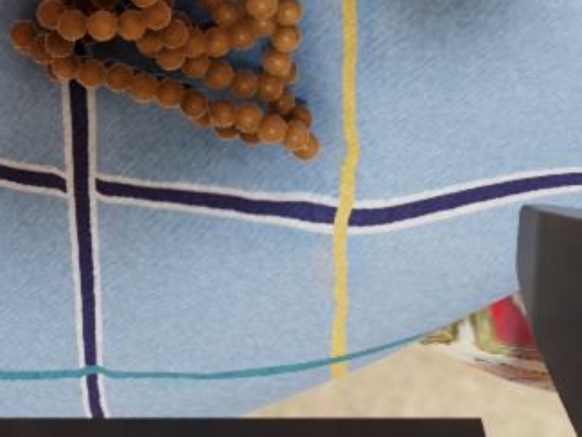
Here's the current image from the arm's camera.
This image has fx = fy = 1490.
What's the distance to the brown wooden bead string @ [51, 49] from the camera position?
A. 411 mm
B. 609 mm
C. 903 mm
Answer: A
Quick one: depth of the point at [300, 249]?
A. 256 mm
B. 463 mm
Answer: B
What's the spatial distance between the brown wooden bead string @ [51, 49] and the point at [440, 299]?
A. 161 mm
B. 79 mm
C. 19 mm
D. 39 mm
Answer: A
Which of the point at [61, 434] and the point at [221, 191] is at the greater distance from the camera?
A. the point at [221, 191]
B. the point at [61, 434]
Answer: A
